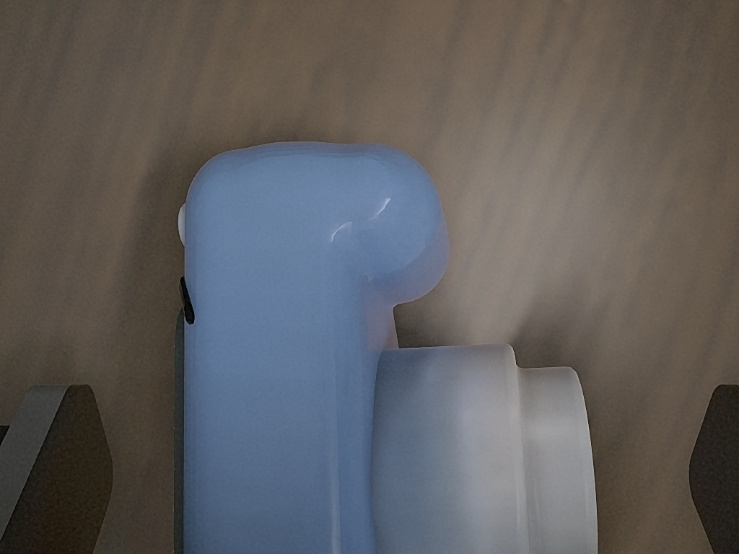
Question: Find the depth of the point at (709, 51).
Answer: 15.3 centimeters

Question: Estimate the left/right move needed to align the gripper with the point at (709, 51).
Answer: 6.0 centimeters to the right

Question: Is the point at (688, 58) still farther away than 8 centimeters along the line the tool tip is pointing? Return a boolean.
Answer: False

Question: how far do I still have to push forward to be even with the point at (493, 220)
Answer: 4.2 centimeters

Question: For alignment with the point at (493, 220), would you move the gripper left or right?
Answer: Right

Question: Sideways, where's the point at (688, 58) compared to the fingertips?
Answer: 5.6 centimeters to the right

